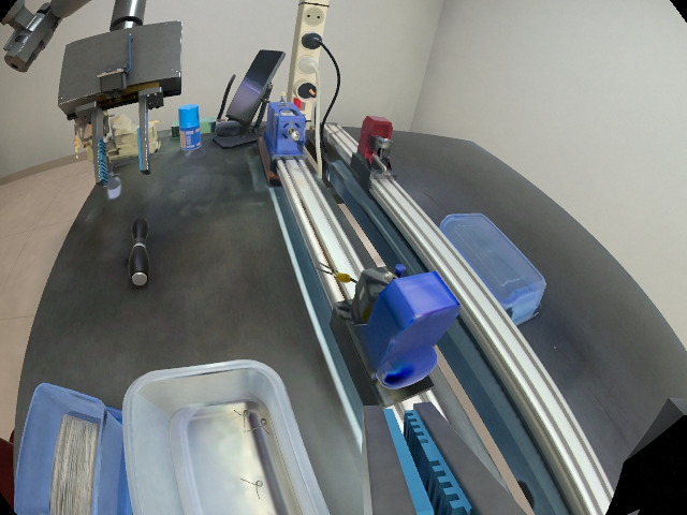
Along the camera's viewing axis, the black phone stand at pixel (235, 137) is 51.4 centimeters out.
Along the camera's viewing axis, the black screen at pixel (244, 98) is 50.8 centimeters out.
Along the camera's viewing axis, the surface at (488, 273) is 28.1 centimeters out.
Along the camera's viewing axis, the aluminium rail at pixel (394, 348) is 13.8 centimeters out.
